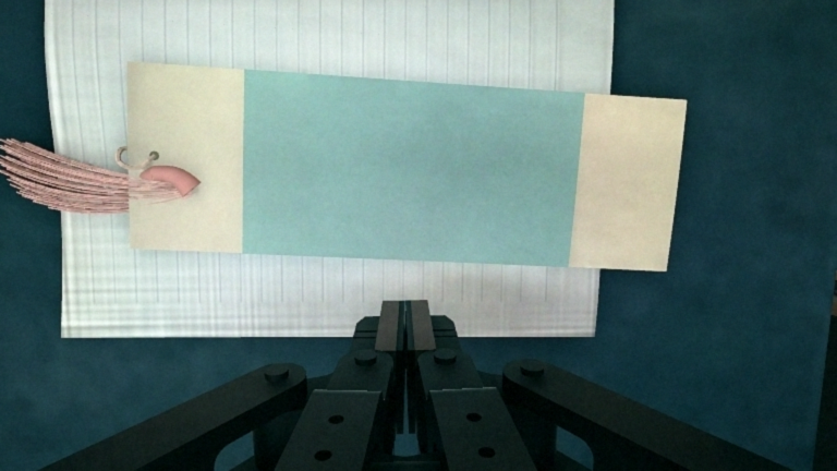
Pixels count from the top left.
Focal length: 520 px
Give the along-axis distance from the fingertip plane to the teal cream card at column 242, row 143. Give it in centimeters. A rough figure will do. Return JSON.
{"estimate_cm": 6}
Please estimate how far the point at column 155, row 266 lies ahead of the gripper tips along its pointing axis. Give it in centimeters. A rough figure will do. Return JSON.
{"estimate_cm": 5}
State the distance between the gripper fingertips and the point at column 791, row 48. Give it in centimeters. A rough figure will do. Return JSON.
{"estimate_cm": 20}
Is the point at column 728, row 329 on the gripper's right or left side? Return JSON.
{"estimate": "right"}
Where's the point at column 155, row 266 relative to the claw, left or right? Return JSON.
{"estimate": "left"}
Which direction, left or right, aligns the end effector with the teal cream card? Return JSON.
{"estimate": "left"}
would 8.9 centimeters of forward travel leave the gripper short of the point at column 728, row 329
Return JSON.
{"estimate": false}
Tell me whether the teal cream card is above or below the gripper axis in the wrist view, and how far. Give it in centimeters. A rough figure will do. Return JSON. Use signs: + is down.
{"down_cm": -5}
